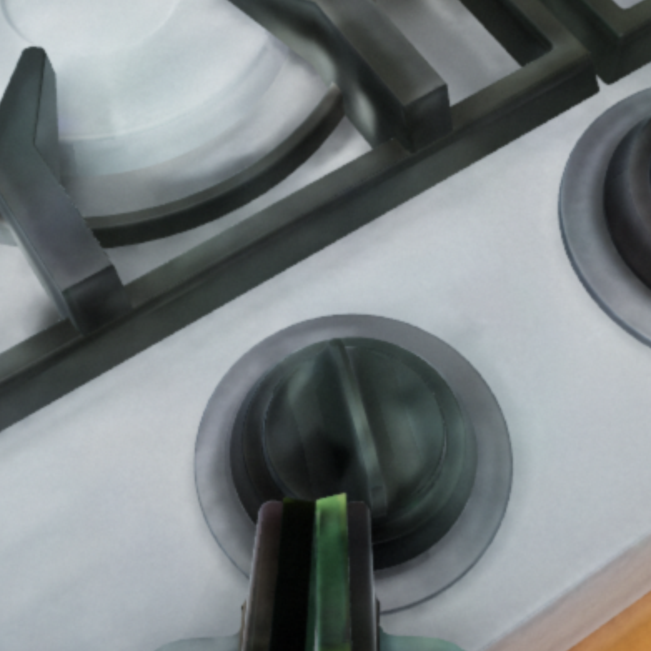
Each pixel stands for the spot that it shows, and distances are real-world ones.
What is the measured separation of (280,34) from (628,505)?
4.08 inches

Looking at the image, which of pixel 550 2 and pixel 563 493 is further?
pixel 550 2

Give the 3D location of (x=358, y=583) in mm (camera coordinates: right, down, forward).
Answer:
(4, 30, 134)

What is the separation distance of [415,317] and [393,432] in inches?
1.19

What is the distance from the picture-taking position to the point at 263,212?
19.1cm

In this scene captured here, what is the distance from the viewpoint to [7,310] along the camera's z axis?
7.63 inches

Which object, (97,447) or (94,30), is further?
(94,30)

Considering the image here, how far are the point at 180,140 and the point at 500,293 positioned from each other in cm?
6.4

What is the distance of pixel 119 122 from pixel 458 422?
0.08 metres

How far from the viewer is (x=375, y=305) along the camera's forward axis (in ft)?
0.64

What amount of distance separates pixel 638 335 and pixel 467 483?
0.136ft

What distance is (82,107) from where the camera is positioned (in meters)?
0.20

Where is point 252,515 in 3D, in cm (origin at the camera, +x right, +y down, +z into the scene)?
(-1.1, 2.9, 17.2)

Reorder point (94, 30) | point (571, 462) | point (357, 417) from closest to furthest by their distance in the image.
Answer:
1. point (357, 417)
2. point (571, 462)
3. point (94, 30)

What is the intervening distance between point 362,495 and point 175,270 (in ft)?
0.17

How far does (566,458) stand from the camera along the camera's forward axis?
181 millimetres

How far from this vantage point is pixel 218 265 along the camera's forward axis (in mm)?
187

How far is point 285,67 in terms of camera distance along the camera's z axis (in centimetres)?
21.7

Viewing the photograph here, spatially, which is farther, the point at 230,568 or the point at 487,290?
the point at 487,290

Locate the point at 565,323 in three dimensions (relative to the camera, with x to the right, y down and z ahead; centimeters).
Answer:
(4.0, 0.0, 19.2)

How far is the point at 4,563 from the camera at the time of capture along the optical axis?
0.17 metres

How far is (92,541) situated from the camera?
17.6 centimetres

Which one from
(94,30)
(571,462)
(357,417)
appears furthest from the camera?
(94,30)
